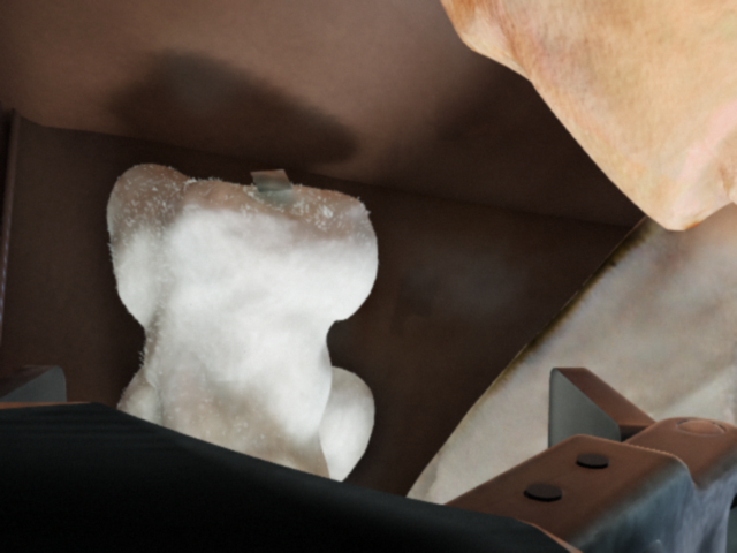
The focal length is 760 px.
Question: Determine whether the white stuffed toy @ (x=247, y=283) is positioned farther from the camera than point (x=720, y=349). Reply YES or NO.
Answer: YES

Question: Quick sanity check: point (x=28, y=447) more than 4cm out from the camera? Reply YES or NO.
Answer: NO

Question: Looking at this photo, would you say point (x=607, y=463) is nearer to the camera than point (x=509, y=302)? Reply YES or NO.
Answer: YES

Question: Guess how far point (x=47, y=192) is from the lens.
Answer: 35.5cm

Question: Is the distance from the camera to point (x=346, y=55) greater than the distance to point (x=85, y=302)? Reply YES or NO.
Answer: NO

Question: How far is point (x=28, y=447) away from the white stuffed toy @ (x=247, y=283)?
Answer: 24.9cm

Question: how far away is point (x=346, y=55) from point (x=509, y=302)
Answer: 14.5cm

